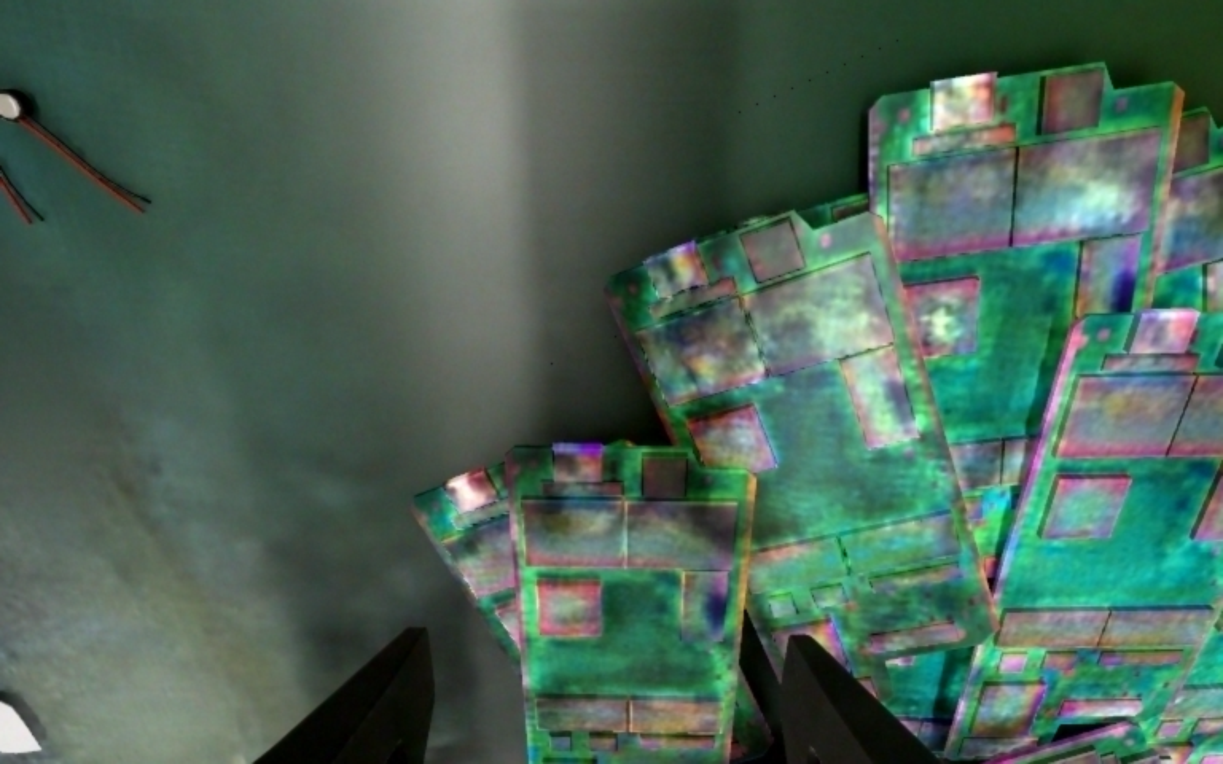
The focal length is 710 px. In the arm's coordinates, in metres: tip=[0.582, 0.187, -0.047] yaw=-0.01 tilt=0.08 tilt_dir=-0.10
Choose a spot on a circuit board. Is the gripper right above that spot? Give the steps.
Circuit board: at (653, 535)
Spot straight below the gripper: (601, 580)
Error right in the picture ≈ 0.009 m
Error up in the picture ≈ 0.011 m
Picture right, in the arm's axes = (cos(yaw), sin(yaw)) = (cos(-0.01), sin(-0.01)) = (1.000, -0.010)
Picture up, in the arm's axes = (-sin(yaw), cos(yaw)) = (0.010, 1.000)
Move = error right × picture right + error up × picture up = 0.009 × (1.000, -0.010) + 0.011 × (0.010, 1.000) = (0.009, 0.011) m
Target = tip + move = (0.582, 0.187) + (0.009, 0.011) = (0.591, 0.198) m
Distance to move = √(0.009² + 0.011²) = 0.014 m
Lined up (within 0.02 m)? 0.014 < 0.02, so yes
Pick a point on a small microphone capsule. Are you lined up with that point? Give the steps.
Small microphone capsule: at (10, 102)
Spot straight below the gripper: (601, 580)
Error right in the picture ≈ -0.074 m
Error up in the picture ≈ 0.074 m
Picture right, in the arm's axes = (cos(yaw), sin(yaw)) = (cos(-0.01), sin(-0.01)) = (1.000, -0.010)
Picture up, in the arm's axes = (-sin(yaw), cos(yaw)) = (0.010, 1.000)
Move = error right × picture right + error up × picture up = -0.074 × (1.000, -0.010) + 0.074 × (0.010, 1.000) = (-0.073, 0.075) m
Target = tip + move = (0.582, 0.187) + (-0.073, 0.075) = (0.509, 0.262) m
Distance to move = √((-0.073)² + 0.075²) = 0.105 m
Lined up (within 0.02 m)? 0.105 ≥ 0.02, so no
